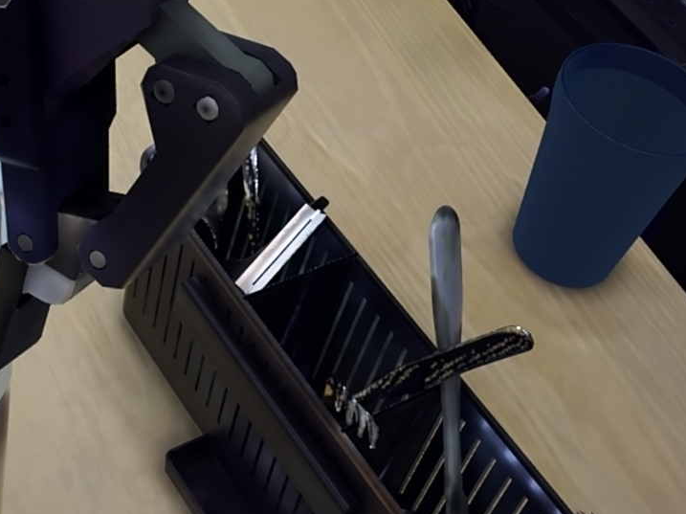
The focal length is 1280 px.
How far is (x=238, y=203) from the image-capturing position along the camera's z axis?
623mm

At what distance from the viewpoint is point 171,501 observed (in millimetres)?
587

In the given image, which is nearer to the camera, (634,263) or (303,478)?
(303,478)

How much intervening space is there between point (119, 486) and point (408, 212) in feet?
0.810

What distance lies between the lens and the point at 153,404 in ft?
2.028

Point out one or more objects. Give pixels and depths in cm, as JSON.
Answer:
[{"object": "blue cup", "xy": [618, 145], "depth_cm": 63.2}, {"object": "dark utensil", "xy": [346, 408], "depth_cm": 45.2}]

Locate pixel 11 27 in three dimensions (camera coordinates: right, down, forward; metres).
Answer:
(-0.067, -0.046, 0.253)

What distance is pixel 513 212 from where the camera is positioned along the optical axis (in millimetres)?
762

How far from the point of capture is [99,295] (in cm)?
65.3

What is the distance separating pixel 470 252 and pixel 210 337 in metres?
0.229

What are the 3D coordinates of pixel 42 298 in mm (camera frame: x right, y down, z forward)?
(-69, 10, 292)

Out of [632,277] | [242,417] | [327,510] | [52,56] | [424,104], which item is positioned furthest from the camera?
[424,104]

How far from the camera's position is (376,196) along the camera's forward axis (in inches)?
29.32

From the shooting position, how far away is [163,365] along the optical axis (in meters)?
0.621

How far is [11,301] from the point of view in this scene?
294 millimetres

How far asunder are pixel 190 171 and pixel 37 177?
38mm

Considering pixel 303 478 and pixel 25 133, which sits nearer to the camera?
pixel 25 133
